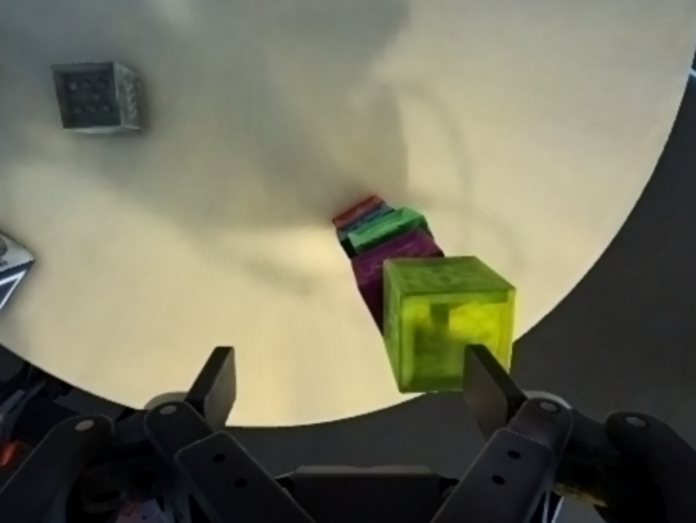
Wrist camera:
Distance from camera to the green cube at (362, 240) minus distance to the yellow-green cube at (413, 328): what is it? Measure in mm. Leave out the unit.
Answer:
119
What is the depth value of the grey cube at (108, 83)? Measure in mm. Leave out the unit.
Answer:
354
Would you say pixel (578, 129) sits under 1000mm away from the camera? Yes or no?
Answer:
Yes
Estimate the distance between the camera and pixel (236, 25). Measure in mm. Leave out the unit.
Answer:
398
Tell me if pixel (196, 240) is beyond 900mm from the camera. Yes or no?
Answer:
No
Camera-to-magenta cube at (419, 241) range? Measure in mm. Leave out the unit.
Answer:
277
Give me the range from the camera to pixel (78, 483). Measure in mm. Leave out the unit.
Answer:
99
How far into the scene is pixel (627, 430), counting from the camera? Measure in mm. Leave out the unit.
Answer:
104
